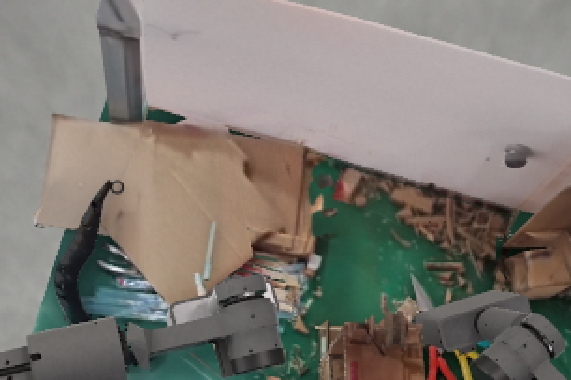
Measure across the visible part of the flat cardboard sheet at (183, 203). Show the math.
True span ~ 26.7 cm
Edge pixels: (139, 144), (235, 271)
Span in pixels = sqrt((235 - 139)**2 + (271 - 144)**2) = 159 px
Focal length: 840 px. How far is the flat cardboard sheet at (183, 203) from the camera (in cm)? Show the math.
Distance = focal length * true span / span in pixels = 840 * 26.7 / 159 = 141.1 cm
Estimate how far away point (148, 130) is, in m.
1.40
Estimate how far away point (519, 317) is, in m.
1.05
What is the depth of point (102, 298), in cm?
128.9
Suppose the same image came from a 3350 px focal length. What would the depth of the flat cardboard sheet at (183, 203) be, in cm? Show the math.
Distance = focal length * true span / span in pixels = 3350 * 26.7 / 159 = 562.5 cm
